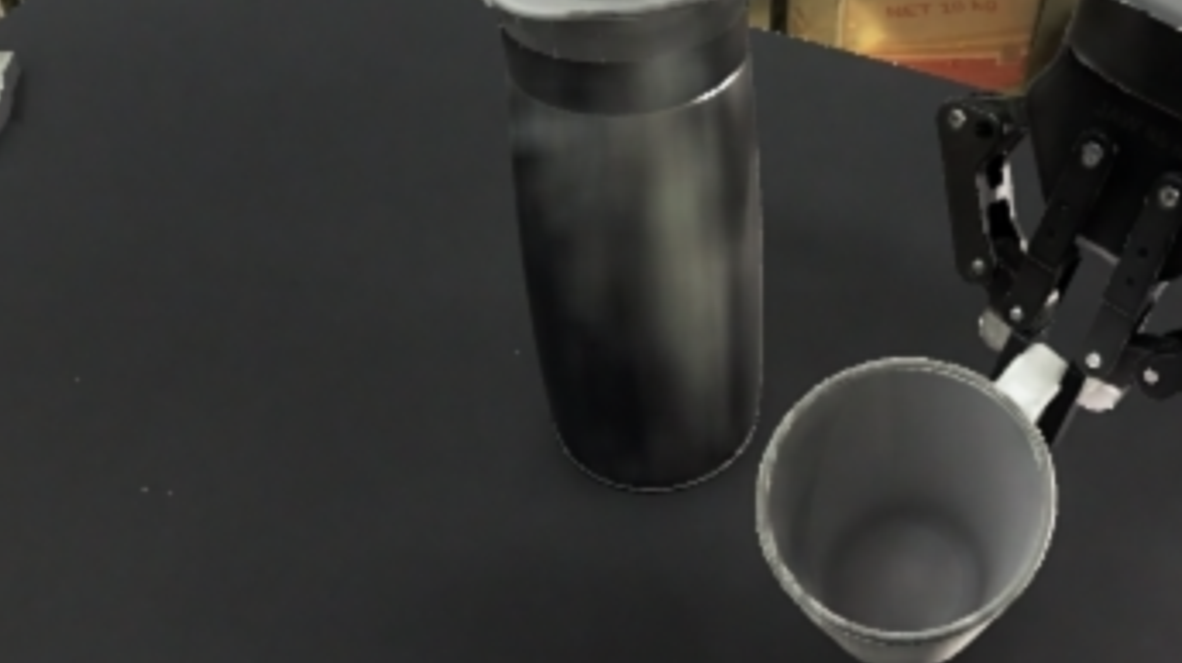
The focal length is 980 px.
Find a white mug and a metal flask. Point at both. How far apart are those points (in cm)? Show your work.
White mug: pixel (963, 499), depth ≈ 35.3 cm
Metal flask: pixel (675, 403), depth ≈ 37.6 cm
Gap in the image plane ≈ 11.3 cm
Depth gap = 37.6 − 35.3 = 2.3 cm
Total distance = √(gap in the image plane² + depth gap²) = √(11.3² + 2.3²) = 11.5 cm
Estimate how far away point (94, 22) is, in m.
0.715
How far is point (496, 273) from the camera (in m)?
0.509
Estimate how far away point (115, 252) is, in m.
0.522
